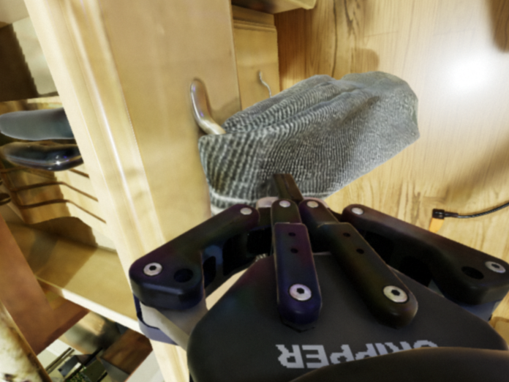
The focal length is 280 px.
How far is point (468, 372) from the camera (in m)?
0.037
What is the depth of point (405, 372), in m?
0.038
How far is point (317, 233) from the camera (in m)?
0.108
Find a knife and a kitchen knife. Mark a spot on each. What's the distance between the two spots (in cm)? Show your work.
Knife: at (10, 121), depth ≈ 23.5 cm
Kitchen knife: at (36, 154), depth ≈ 21.8 cm
Offset across the image ≈ 4.5 cm
Depth offset = 23.5 - 21.8 = 1.7 cm
Total distance = sqrt(offset across the image^2 + depth offset^2) = sqrt(4.5^2 + 1.7^2) = 4.8 cm
